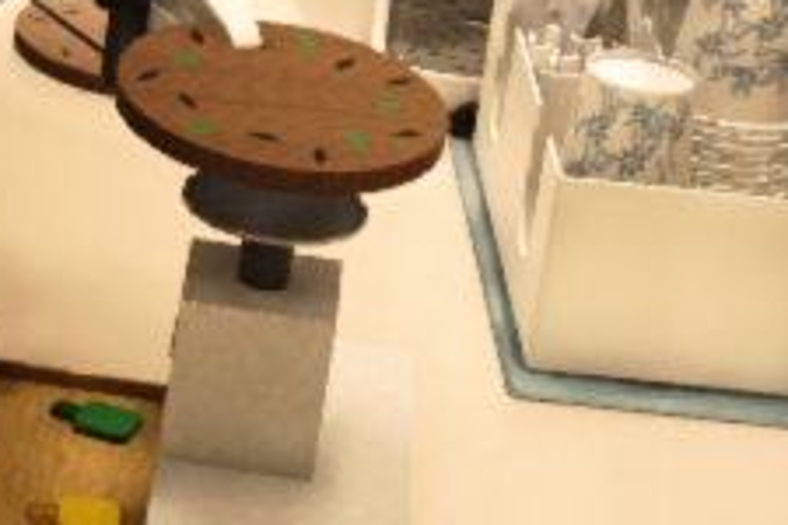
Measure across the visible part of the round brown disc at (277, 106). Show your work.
True size ≈ 13.5 cm
Opposite edges: (116, 80), (447, 135)
Size in the image = √((447 − 116)² + (135 − 80)²) = 336 px
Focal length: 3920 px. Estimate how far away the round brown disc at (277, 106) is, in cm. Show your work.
Distance from the camera = focal length × true size / size in the image = 3920 × 13.5 / 336 = 157.5 cm
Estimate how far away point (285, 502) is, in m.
1.58
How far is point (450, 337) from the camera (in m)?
1.86
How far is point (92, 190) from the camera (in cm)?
196.9
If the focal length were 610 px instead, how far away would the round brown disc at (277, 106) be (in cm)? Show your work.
Distance from the camera = focal length × true size / size in the image = 610 × 13.5 / 336 = 24.5 cm
